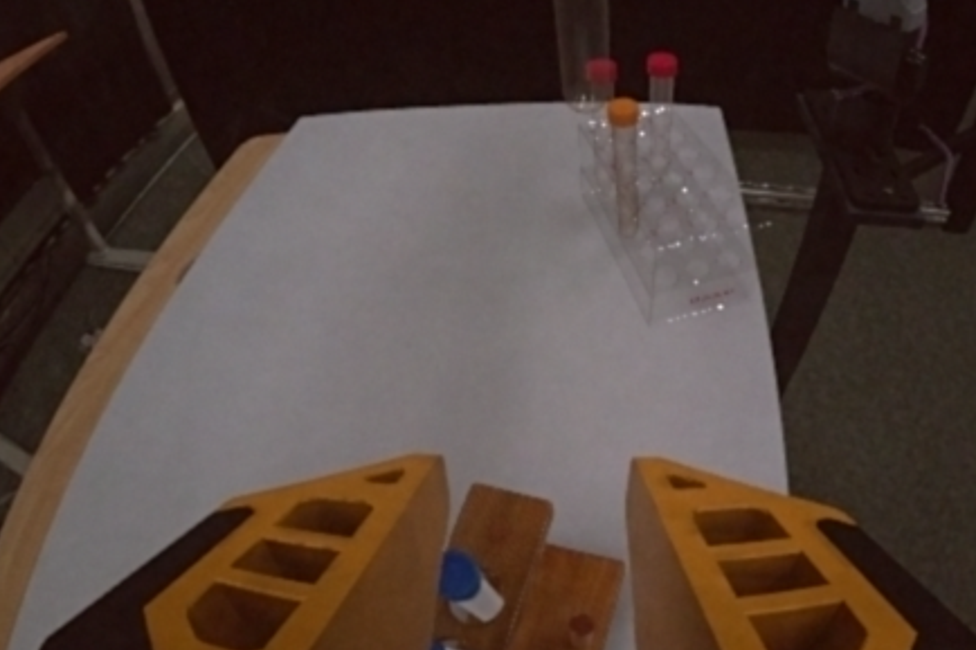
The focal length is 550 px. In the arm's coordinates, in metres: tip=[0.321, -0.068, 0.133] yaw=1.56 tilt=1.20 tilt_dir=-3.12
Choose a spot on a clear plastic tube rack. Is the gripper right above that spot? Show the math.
Clear plastic tube rack: pixel (693, 257)
Where the gripper would land: (572, 619)
Offset right in the picture ≈ 0.074 m
Offset up in the picture ≈ 0.192 m
Picture right, in the arm's axes = (cos(yaw), sin(yaw)) = (cos(1.56), sin(1.56)) = (0.011, 1.000)
Picture up, in the arm's axes = (-sin(yaw), cos(yaw)) = (-1.000, 0.011)
Move = offset right × picture right + offset up × picture up = 0.074 × (0.011, 1.000) + 0.192 × (-1.000, 0.011) = (-0.191, 0.076) m
New position = tip + move = (0.321, -0.068) + (-0.191, 0.076) = (0.130, 0.008) m
Length of the move = √((-0.191)² + 0.076²) = 0.206 m
Lined up (within 0.02 m)? 0.206 ≥ 0.02, so no
